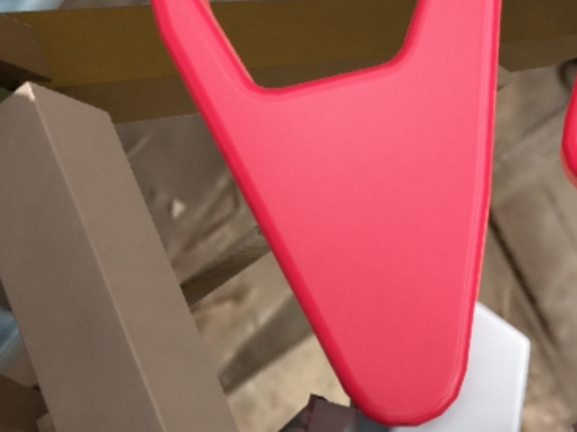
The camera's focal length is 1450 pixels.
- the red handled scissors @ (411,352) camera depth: 14 cm
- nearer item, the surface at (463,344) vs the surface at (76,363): the surface at (463,344)
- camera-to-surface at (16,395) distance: 67 cm
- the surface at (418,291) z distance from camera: 15 cm
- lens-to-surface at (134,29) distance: 47 cm
